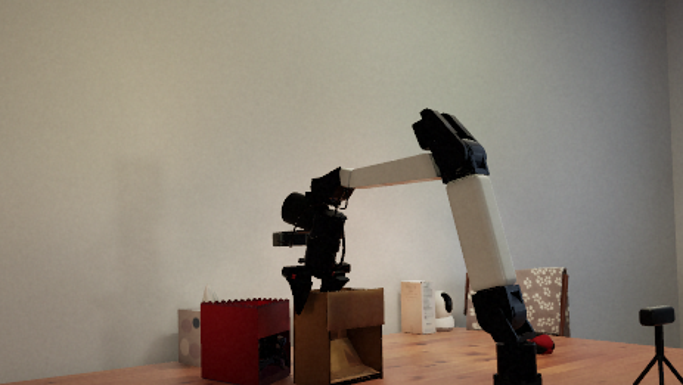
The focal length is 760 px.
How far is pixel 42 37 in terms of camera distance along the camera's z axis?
1.634 metres

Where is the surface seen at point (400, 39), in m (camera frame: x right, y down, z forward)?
(0.178, -0.465, 2.317)

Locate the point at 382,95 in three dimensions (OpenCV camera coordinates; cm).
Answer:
(12.2, -28.8, 225.7)

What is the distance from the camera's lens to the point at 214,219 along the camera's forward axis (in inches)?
73.77

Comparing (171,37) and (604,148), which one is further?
(604,148)

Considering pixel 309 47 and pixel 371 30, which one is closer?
pixel 309 47

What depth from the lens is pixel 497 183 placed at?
100.91 inches

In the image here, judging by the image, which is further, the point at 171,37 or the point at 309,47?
the point at 309,47

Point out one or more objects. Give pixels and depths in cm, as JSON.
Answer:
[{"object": "dark red container", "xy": [238, 348], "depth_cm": 145.1}, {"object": "brown cardboard box", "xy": [345, 337], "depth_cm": 156.0}]

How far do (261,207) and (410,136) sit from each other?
1.924ft

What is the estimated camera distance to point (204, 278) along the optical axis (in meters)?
1.845

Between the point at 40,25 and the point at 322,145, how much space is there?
0.794 m

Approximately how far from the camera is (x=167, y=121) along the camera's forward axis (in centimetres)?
181.0

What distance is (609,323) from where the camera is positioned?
2929mm

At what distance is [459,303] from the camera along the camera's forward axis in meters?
2.410

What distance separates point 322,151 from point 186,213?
1.486ft

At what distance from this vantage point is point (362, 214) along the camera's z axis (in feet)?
7.144

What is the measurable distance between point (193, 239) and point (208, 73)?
1.367 feet
